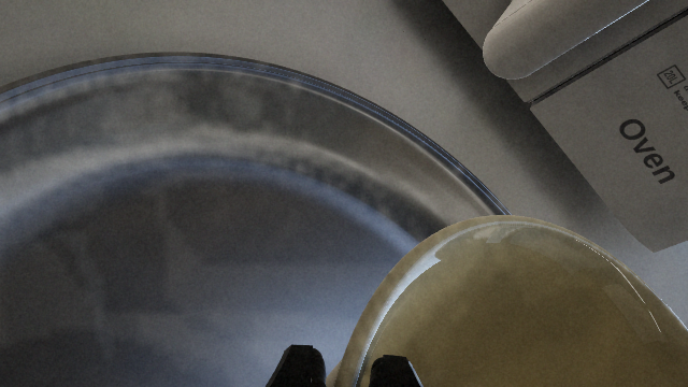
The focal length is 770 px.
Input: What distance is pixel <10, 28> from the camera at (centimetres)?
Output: It's 18.7 centimetres away.
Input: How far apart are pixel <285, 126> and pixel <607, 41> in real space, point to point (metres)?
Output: That's roughly 0.118 metres.
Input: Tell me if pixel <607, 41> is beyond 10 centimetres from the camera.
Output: yep
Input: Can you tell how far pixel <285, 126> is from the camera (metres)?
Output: I'd say 0.220 metres.
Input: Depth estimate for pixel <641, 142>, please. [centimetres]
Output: Looks like 27.6 centimetres.
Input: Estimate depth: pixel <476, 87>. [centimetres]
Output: Approximately 31.1 centimetres.
